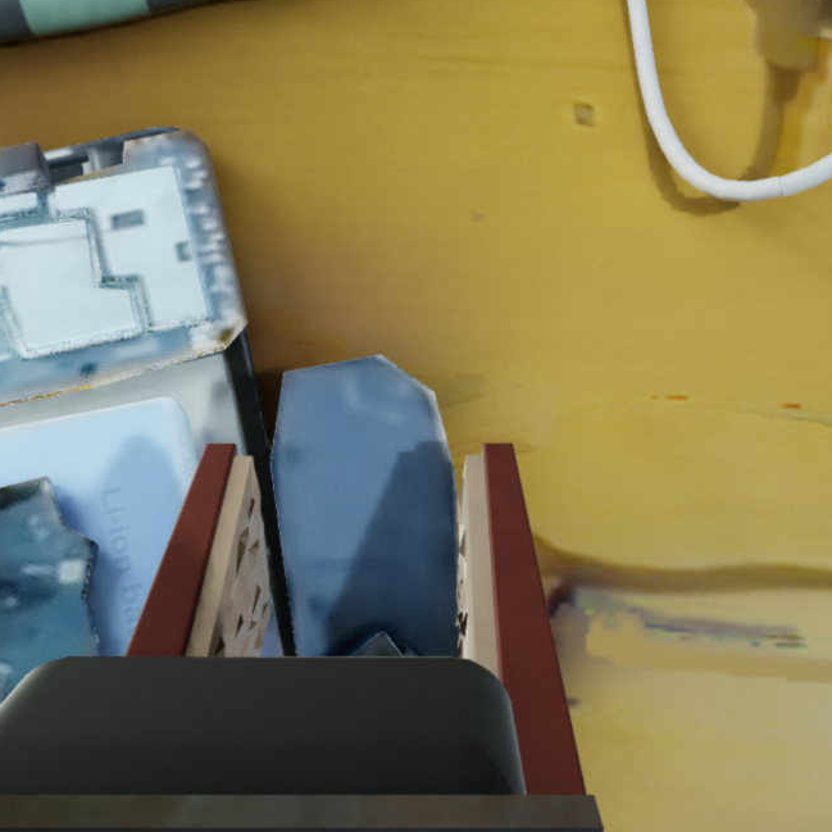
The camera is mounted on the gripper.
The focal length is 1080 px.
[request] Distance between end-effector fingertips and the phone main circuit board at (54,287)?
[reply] 3.5 inches
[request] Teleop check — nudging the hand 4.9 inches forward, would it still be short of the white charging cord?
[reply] no
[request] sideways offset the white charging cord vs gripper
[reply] 2.3 inches to the right
